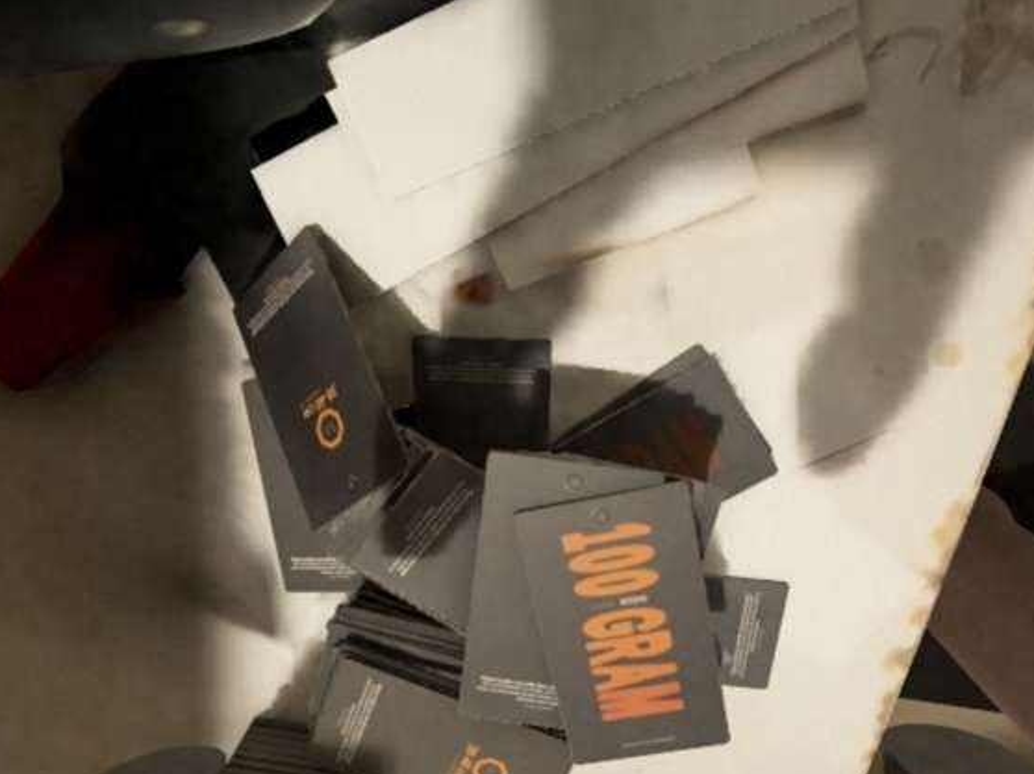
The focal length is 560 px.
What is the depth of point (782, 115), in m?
0.175
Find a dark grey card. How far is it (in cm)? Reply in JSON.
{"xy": [629, 637], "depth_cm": 16.7}
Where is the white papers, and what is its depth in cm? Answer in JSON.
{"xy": [542, 137], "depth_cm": 17.8}
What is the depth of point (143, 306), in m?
0.193
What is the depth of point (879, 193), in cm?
18.2
